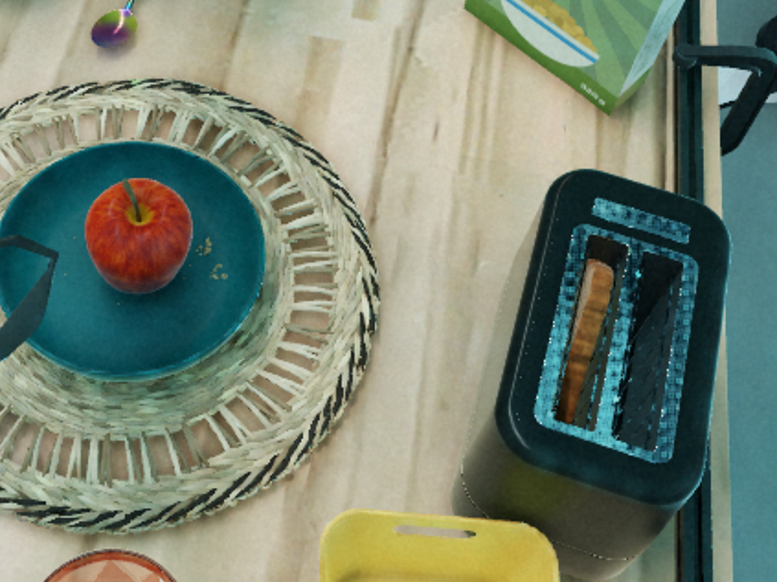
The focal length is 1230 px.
the red apple @ (120, 234) physical width = 75 mm.
viewer distance to the orange red cup @ (125, 579) = 676 mm.
